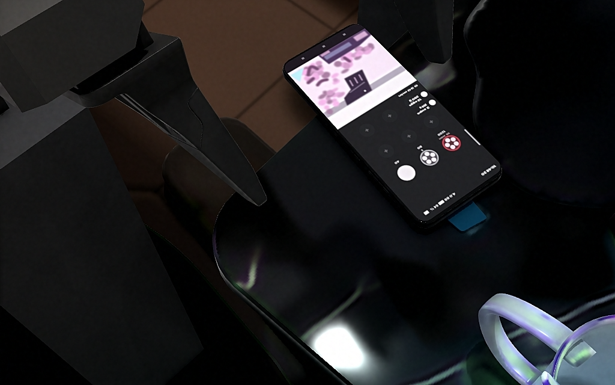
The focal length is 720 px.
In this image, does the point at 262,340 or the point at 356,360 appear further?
the point at 262,340

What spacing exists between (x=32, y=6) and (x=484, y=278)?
348 mm

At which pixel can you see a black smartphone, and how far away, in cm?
(429, 144), 48.4 cm

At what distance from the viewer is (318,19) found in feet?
4.54

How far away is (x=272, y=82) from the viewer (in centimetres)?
131.7

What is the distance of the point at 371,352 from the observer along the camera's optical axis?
43.0 centimetres

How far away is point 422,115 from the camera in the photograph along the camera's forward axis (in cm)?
49.6

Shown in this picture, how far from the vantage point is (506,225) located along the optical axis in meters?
0.47

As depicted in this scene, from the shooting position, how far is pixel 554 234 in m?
0.47

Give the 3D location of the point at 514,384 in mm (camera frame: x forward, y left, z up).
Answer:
(420, -121, -112)

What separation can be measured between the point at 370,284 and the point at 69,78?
30.5 cm

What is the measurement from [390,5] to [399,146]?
0.54 m

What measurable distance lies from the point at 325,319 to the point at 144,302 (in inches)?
16.53

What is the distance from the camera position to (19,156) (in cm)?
49.8

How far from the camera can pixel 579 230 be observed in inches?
18.36

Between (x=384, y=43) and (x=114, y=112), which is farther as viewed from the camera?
(x=114, y=112)

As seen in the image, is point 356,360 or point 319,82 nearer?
point 356,360

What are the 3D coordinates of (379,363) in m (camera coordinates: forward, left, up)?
(0.427, -0.043, -0.101)
